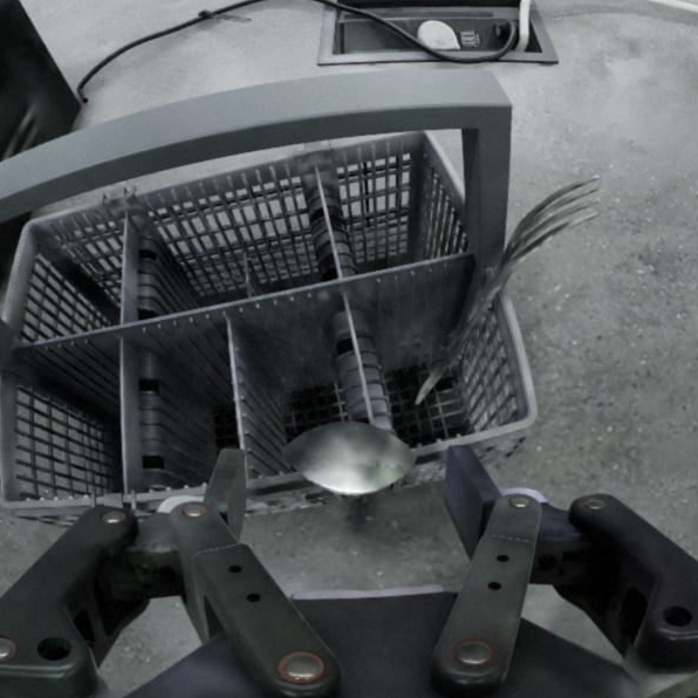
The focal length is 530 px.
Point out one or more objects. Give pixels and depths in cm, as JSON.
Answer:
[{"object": "fork", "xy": [522, 228], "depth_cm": 17.3}, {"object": "grey cutlery basket", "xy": [344, 321], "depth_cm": 23.2}, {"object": "utensil", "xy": [329, 453], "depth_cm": 13.8}]

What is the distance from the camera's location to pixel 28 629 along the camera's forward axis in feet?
0.24

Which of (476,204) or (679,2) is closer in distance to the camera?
(476,204)

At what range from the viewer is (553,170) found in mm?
369

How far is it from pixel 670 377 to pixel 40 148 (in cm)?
35.3

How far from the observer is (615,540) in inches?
4.15

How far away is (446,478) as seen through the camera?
6.64 inches

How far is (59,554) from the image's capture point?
94 mm

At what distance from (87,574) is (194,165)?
0.37 m

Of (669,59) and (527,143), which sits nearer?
(527,143)

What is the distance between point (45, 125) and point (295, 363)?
0.34 m

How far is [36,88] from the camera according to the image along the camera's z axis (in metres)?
0.37

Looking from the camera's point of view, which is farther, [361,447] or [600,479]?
[600,479]

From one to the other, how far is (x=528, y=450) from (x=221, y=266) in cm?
23.4

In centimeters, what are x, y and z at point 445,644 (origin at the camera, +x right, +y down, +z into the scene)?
(1.6, 4.7, 7.5)

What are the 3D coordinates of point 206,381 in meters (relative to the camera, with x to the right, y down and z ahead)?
(-0.076, 0.018, 0.280)

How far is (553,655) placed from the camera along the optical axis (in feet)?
0.25

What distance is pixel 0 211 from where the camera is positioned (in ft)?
0.40
